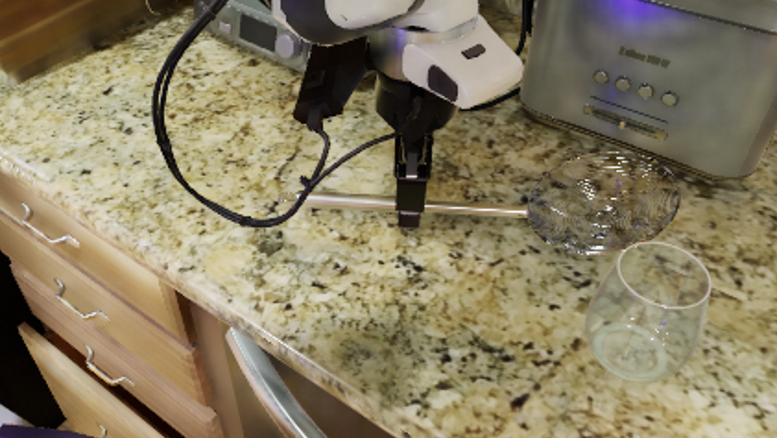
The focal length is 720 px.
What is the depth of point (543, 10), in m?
0.754
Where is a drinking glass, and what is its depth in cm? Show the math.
Position in the image: (641, 335)
Edge pixels: (617, 377), (680, 249)
Size in pixels = sqrt((680 - 617)^2 + (377 - 249)^2) = 143 px
Actual size: about 11.1 cm
Depth = focal length * actual size / size in pixels = 720 * 11.1 / 143 = 55.9 cm
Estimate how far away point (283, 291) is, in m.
0.674
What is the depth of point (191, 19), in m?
1.053
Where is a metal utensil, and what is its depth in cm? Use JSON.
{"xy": [466, 209], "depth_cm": 71.9}
